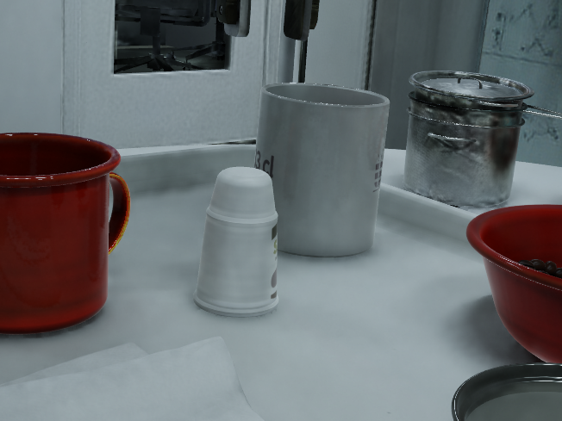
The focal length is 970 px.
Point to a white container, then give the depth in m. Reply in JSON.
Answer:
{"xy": [223, 282], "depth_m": 0.493}

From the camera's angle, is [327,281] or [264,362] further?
[327,281]

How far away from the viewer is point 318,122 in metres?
0.572

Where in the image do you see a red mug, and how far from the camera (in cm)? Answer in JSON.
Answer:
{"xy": [39, 218], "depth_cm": 43.9}

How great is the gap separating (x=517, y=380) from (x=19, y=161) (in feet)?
0.923

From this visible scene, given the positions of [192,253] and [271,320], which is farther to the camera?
[192,253]

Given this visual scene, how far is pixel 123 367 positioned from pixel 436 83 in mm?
490

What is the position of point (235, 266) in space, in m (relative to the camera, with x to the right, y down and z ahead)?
(-0.023, 0.028, 0.490)

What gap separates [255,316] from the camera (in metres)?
0.498

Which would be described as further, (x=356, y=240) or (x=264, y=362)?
(x=356, y=240)

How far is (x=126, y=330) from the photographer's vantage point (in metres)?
0.472

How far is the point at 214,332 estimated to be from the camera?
476 millimetres

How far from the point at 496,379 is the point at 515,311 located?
0.302 feet

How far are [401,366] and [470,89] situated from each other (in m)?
0.355

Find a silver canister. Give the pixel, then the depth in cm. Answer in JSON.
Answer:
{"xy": [431, 165], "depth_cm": 75.3}

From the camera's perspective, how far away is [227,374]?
0.370 metres

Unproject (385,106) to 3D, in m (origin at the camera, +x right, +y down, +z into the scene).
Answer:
(0.065, -0.064, 0.592)

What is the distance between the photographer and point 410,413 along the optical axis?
0.410 meters

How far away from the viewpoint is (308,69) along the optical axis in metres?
2.036

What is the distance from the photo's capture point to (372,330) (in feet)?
1.620

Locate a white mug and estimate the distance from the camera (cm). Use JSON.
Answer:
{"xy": [321, 178], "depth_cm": 58.1}
